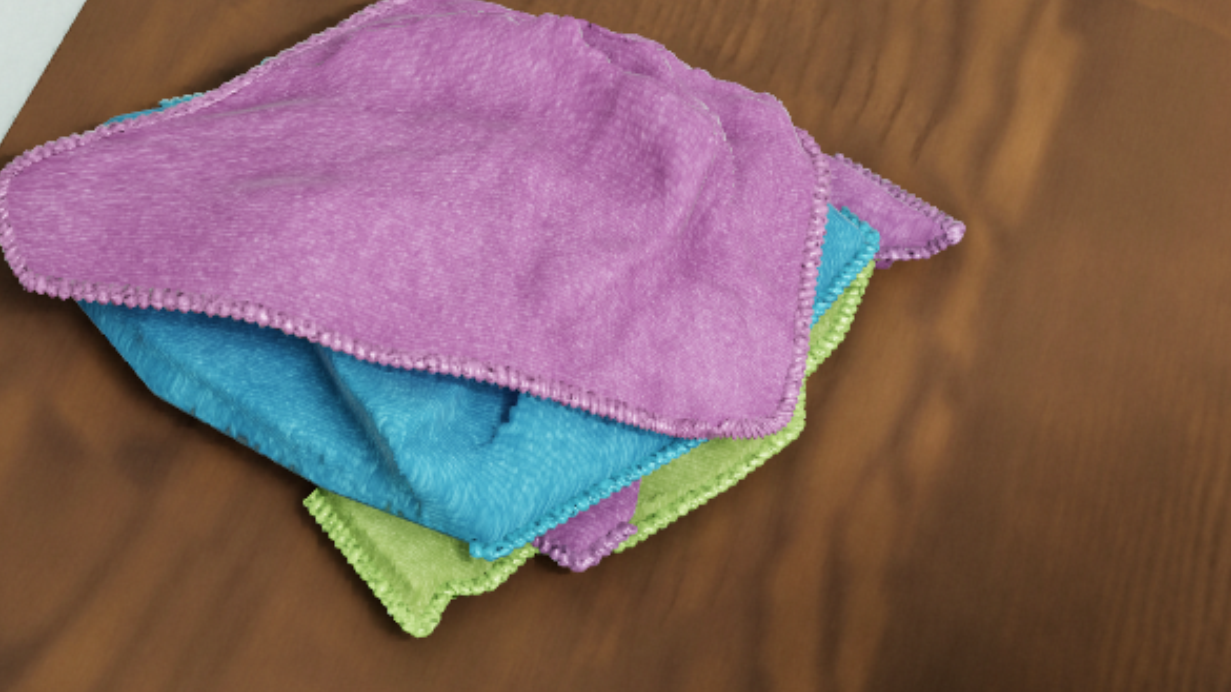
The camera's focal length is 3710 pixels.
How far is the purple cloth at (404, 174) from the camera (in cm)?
125.1
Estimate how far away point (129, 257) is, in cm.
120.7
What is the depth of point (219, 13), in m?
1.354
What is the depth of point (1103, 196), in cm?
131.1
